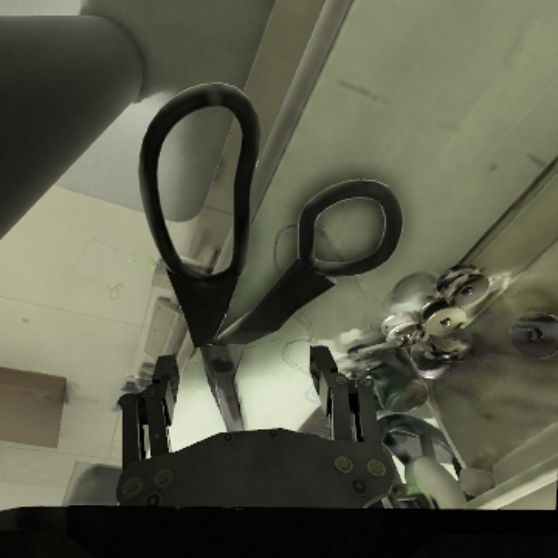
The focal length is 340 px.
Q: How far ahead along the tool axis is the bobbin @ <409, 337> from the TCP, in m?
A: The bobbin @ <409, 337>: 0.008 metres.
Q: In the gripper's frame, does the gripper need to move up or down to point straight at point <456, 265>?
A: The gripper should go up.
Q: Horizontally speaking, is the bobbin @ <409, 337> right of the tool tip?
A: Yep
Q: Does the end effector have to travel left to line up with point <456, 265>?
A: Nope
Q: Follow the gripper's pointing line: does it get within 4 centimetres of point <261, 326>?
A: Yep
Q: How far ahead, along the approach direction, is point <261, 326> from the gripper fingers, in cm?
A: 0.7 centimetres from the fingertips.
